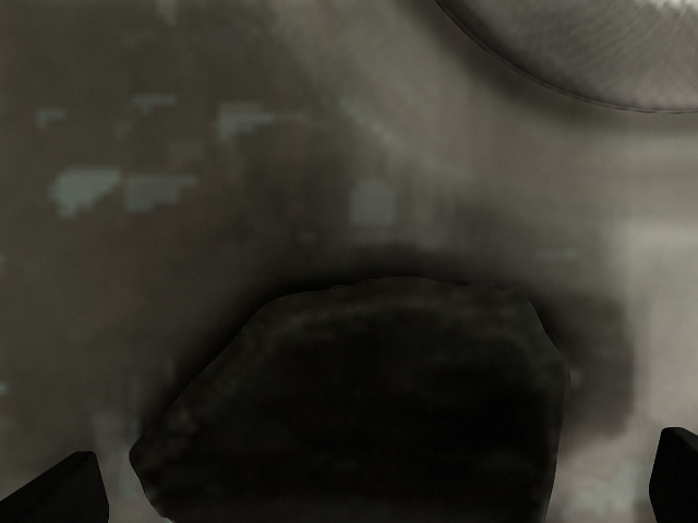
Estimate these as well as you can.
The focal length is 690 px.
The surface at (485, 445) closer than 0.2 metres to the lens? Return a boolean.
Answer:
true
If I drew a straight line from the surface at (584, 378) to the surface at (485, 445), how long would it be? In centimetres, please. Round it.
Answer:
roughly 2 centimetres
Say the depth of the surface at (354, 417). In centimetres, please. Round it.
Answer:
roughly 10 centimetres
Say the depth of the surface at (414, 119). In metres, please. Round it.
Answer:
roughly 0.09 metres
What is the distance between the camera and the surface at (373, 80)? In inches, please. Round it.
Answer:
roughly 4 inches
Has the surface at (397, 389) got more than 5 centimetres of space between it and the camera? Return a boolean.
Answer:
true
